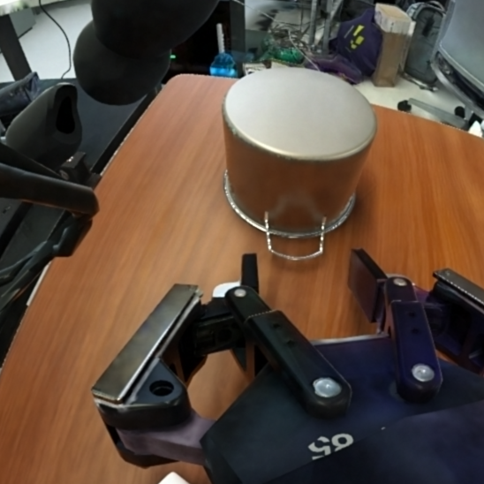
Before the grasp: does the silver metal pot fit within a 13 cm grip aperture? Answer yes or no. Yes
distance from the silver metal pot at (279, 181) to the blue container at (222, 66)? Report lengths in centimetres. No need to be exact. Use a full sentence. A string stretched from the silver metal pot at (279, 181) to the blue container at (222, 66) would measure 140 cm.
